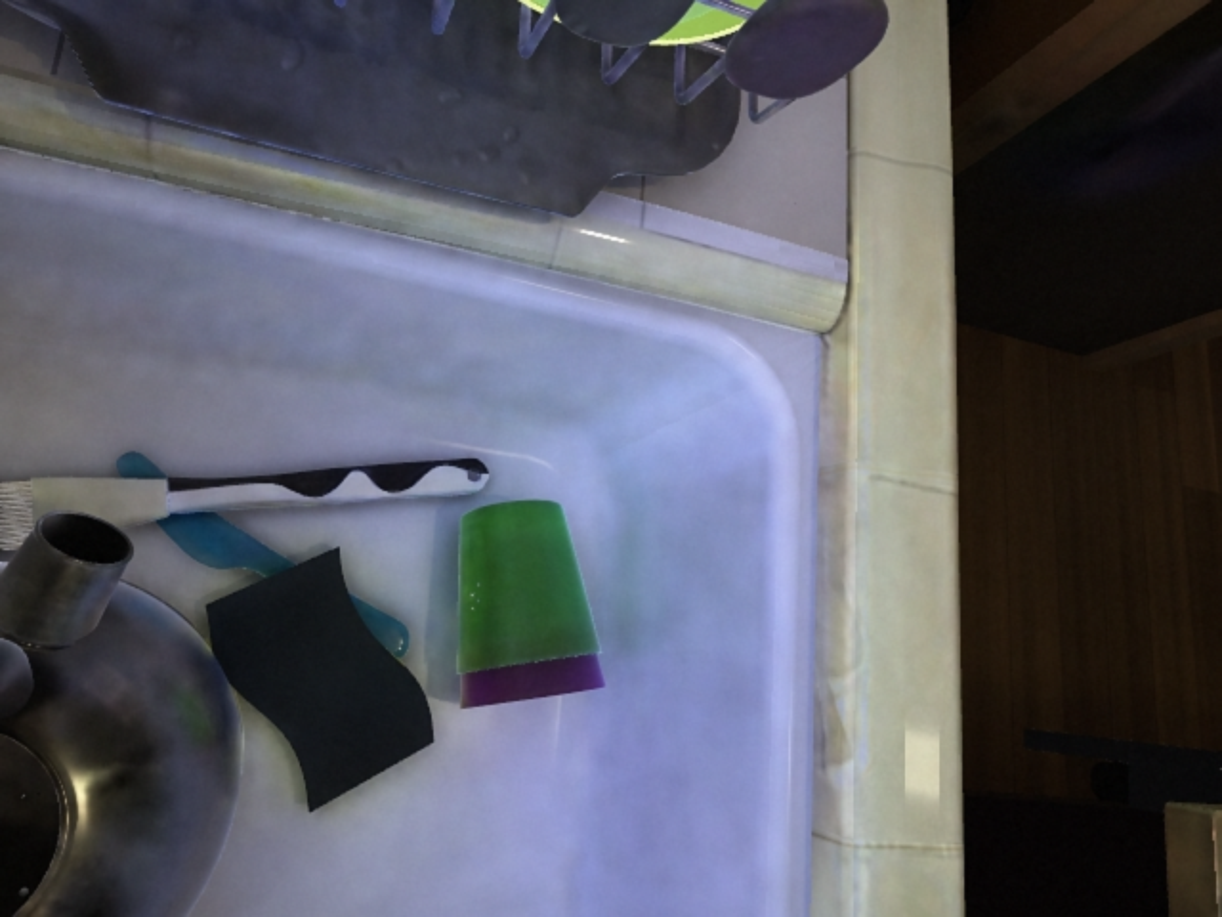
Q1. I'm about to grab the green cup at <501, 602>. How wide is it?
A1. 0.064 m.

